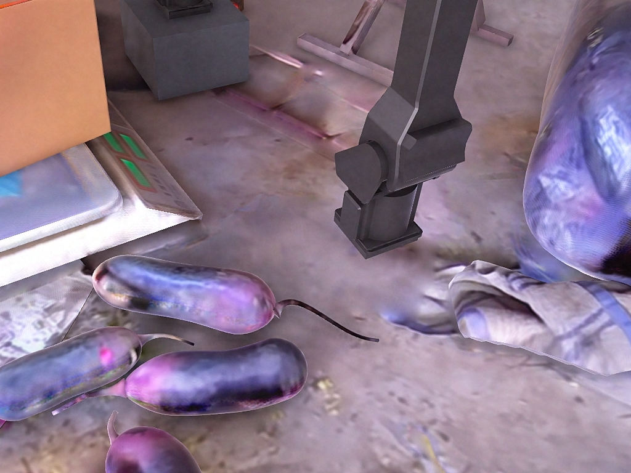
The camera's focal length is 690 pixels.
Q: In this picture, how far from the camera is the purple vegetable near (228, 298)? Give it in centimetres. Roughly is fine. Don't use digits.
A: sixty-six centimetres
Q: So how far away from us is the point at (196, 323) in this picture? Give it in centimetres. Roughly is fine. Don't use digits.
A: sixty-eight centimetres
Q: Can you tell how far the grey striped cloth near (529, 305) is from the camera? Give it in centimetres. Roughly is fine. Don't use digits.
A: seventy centimetres
